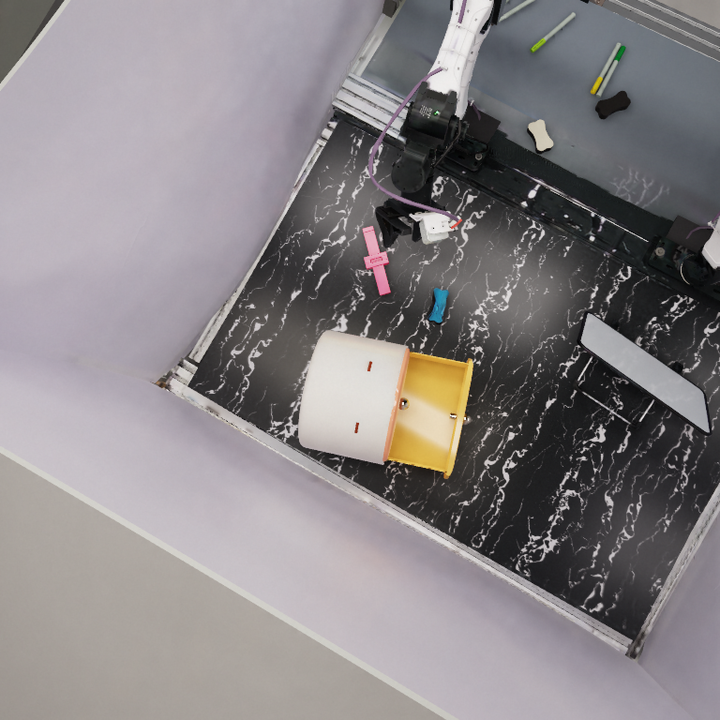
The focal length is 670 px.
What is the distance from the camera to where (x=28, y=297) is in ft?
2.98

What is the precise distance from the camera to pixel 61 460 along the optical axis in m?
0.62

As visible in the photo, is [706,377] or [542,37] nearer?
[706,377]

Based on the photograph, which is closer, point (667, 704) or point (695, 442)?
point (667, 704)

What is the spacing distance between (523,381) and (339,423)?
0.46 meters

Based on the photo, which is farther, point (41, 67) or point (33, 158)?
point (33, 158)

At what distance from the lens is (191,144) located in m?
1.01

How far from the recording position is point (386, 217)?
1228 millimetres

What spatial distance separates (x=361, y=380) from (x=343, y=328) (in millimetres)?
292

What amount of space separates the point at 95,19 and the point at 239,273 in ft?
2.76

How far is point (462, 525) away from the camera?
1433mm

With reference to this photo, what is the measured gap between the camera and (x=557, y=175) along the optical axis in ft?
4.93

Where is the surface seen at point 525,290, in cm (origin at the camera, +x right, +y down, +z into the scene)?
(36.5, -15.4, 148.0)

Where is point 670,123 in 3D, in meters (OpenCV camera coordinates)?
(0.694, -0.529, 1.497)

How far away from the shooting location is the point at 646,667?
53.26 inches

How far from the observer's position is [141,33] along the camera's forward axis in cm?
75.5

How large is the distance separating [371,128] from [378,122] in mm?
24
